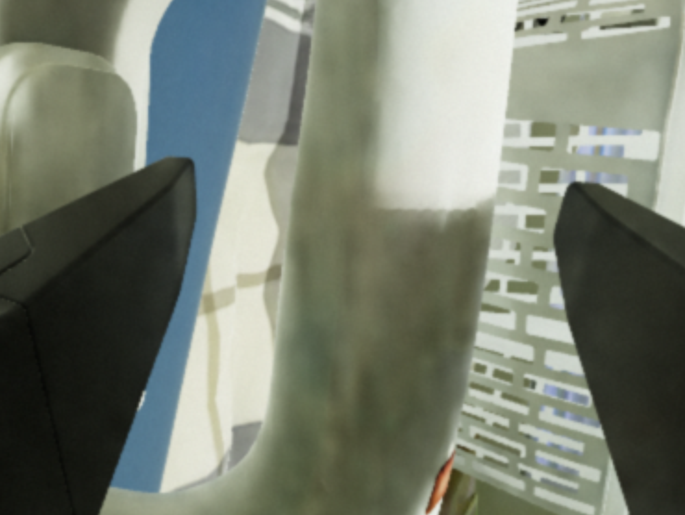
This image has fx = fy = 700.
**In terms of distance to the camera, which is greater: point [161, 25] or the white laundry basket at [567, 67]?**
white laundry basket at [567, 67]

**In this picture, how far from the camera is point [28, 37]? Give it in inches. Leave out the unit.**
4.4

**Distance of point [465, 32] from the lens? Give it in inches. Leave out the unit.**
3.3

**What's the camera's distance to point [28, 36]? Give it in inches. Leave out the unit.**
4.4

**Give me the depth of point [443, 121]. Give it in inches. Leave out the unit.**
3.3

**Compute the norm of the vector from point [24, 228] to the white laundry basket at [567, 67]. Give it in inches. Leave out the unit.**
20.6

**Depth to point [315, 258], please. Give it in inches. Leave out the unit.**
3.5

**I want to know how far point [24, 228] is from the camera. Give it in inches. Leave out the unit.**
2.9

